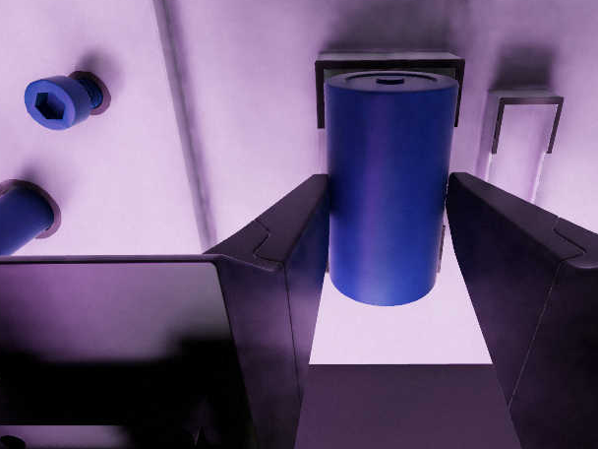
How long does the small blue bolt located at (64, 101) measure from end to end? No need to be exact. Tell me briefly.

close to 2 centimetres

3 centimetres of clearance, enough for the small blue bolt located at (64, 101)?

yes

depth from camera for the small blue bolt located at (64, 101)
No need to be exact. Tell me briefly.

Somewhere near 11 centimetres.

